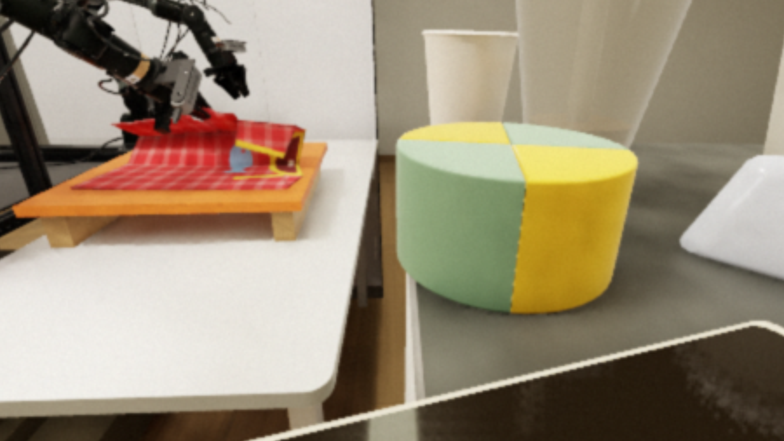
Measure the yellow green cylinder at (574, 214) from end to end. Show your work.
Actual size ≈ 5.3 cm
Edge pixels: (573, 308), (575, 148)
Size in pixels = √((575 - 573)² + (308 - 148)²) = 160 px
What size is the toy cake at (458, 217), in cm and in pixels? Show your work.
Actual size ≈ 5.5 cm
Edge pixels: (455, 301), (462, 141)
Size in pixels = √((462 - 455)² + (301 - 141)²) = 160 px
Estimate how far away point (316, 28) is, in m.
1.438
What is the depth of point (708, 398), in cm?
8.7
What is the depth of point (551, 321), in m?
0.125
